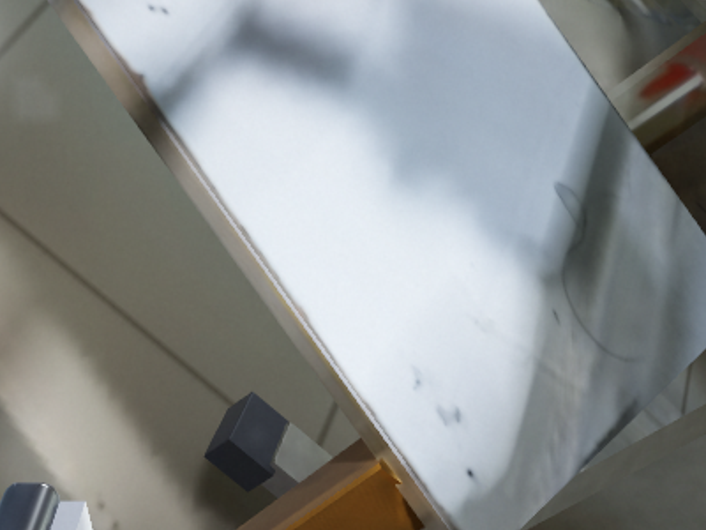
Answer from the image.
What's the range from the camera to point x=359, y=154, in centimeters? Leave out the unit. 79.3
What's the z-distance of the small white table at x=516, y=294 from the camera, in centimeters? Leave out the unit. 82.5
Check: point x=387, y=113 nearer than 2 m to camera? yes
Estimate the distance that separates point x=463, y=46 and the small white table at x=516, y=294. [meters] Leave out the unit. 0.172
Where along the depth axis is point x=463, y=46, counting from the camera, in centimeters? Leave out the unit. 91.5
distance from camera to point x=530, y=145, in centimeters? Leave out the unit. 91.1
